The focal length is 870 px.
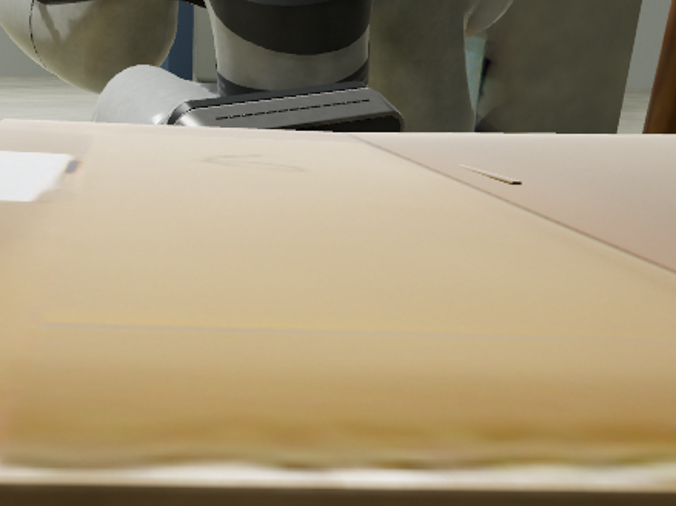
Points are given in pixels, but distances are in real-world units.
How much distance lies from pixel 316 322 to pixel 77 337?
29 millimetres

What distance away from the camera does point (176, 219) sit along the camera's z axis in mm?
158

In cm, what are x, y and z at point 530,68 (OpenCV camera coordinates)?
(29.1, -28.3, 151.9)

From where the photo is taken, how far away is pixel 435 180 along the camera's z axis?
234 mm

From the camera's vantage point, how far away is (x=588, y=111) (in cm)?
166.0

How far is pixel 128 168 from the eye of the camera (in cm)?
21.6

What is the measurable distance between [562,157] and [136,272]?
0.204 metres

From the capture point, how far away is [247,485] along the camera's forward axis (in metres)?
0.062

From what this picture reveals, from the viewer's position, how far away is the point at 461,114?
79.1cm

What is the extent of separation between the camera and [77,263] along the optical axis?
0.120 metres

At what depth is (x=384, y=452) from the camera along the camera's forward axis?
0.070 m

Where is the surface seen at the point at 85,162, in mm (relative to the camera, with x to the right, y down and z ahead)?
(-65, -24, 221)

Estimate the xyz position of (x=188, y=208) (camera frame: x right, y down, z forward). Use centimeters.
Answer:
(-2.9, -0.9, 16.9)

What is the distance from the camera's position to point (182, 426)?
0.070m
